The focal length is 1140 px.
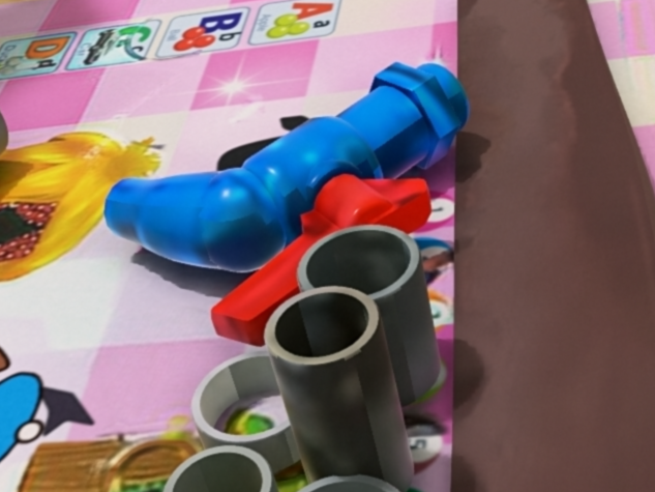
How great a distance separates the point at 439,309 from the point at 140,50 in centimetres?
20.9

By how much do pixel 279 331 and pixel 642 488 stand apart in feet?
0.253

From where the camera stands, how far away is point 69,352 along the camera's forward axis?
1.026 ft

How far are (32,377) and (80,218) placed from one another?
73mm

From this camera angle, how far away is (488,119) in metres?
0.358

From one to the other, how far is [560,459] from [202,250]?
0.374ft

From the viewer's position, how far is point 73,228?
1.185ft

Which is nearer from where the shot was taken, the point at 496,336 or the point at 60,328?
the point at 496,336

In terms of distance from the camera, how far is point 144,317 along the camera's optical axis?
1.045 feet

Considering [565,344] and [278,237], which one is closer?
[565,344]

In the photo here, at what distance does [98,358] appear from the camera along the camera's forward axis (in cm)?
30.8

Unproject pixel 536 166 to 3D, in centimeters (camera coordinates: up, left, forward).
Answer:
(2.3, -6.0, 33.0)

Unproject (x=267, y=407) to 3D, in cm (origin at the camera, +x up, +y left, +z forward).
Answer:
(-4.0, 1.5, 28.1)

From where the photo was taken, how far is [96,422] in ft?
0.948

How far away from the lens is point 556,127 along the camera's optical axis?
0.341 m

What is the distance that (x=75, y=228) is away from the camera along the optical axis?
14.22 inches

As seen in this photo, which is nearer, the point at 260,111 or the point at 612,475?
the point at 612,475
